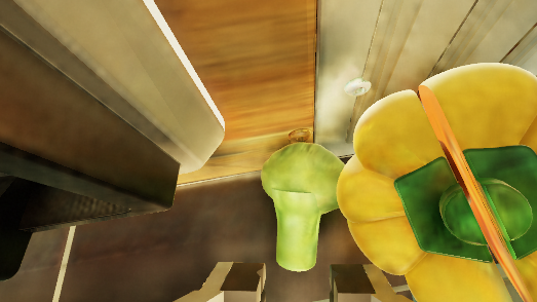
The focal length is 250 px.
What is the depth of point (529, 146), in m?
0.037
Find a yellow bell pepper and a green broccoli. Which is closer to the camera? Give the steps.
Yellow bell pepper: at (420, 226), depth ≈ 4.3 cm
Green broccoli: at (300, 179), depth ≈ 7.7 cm
Depths: 4.3 < 7.7
Closer to the camera: yellow bell pepper
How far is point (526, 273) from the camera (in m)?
0.038
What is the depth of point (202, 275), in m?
0.092
